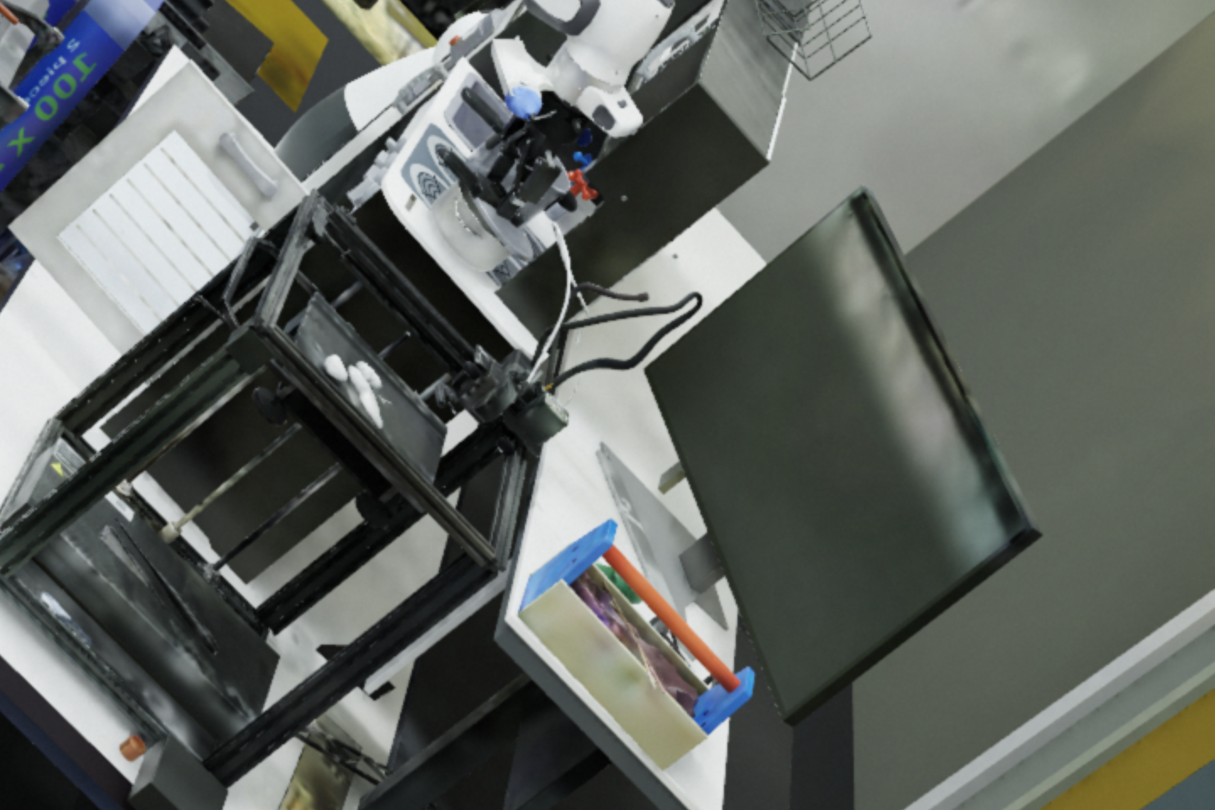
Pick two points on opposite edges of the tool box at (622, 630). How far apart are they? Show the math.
Real span ≈ 26.1 cm
Edge pixels: (553, 555), (713, 729)
Span in the image = sqrt((713 - 553)^2 + (729 - 555)^2) = 236 px
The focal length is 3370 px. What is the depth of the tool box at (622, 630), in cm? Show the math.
Depth = focal length * real span / span in the image = 3370 * 26.1 / 236 = 372.7 cm
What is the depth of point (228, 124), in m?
4.20
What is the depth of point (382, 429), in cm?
386.2
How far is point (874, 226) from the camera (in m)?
4.16
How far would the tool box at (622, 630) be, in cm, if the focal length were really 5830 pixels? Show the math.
Depth = focal length * real span / span in the image = 5830 * 26.1 / 236 = 644.8 cm
